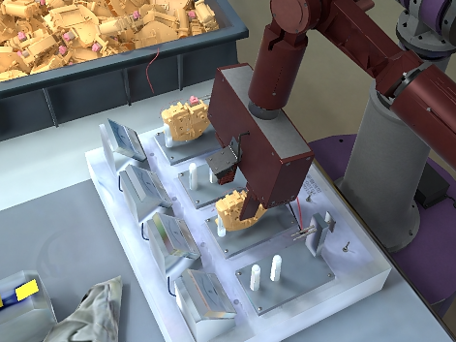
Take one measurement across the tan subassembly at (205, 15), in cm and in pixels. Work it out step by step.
Physical span ≈ 6.3 cm
Endpoints: (196, 2), (215, 29)
Span in pixels = sqrt((215 - 196)^2 + (29 - 2)^2) = 33 px
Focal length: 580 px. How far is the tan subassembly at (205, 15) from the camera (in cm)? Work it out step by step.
Distance from the camera = focal length * physical span / span in pixels = 580 * 6.3 / 33 = 110.7 cm
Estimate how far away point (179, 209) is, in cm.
87.0
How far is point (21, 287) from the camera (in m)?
0.752
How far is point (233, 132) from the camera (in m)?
0.698
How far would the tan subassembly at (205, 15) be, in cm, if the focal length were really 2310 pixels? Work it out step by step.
Distance from the camera = focal length * physical span / span in pixels = 2310 * 6.3 / 33 = 441.0 cm
